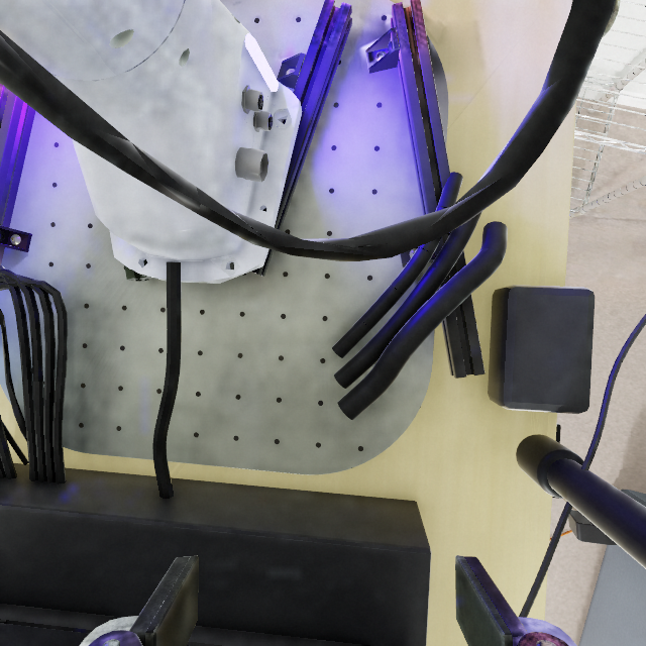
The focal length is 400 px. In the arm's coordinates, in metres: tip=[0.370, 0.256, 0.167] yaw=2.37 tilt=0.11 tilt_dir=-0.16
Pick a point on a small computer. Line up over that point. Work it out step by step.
Small computer: at (528, 319)
Going straight down, the gripper lands at: (345, 413)
Gap right in the picture ≈ 0.150 m
Gap up in the picture ≈ 0.090 m
Picture right, in the arm's axes = (cos(yaw), sin(yaw)) = (cos(2.37), sin(2.37)) = (-0.717, 0.697)
Picture up, in the arm's axes = (-sin(yaw), cos(yaw)) = (-0.697, -0.717)
Move = gap right × picture right + gap up × picture up = 0.150 × (-0.717, 0.697) + 0.090 × (-0.697, -0.717) = (-0.170, 0.040) m
Goal = tip + move = (0.370, 0.256) + (-0.170, 0.040) = (0.200, 0.296) m
Length of the move = √((-0.170)² + 0.040²) = 0.175 m
Lined up to begin with (within 0.02 m)? 0.175 ≥ 0.02, so no
